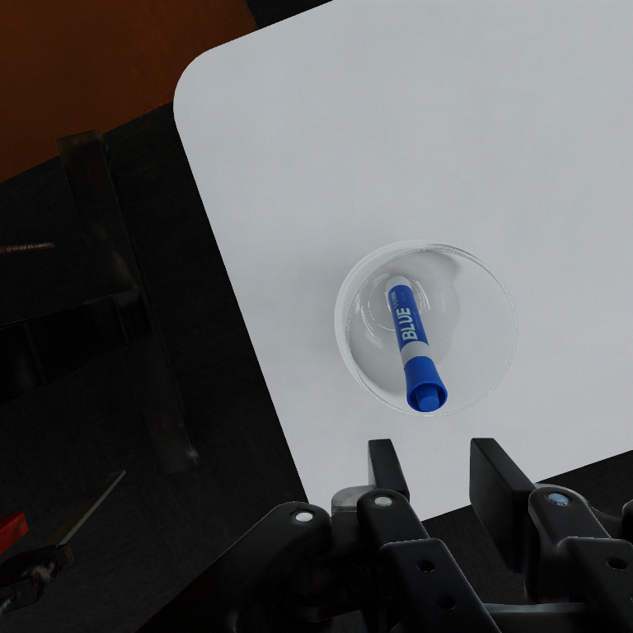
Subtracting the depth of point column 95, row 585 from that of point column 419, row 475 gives -0.699 metres.
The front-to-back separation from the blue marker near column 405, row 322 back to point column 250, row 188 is 0.056 metres.
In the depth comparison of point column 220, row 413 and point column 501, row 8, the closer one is point column 501, row 8.
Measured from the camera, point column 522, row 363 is 0.363 metres away.
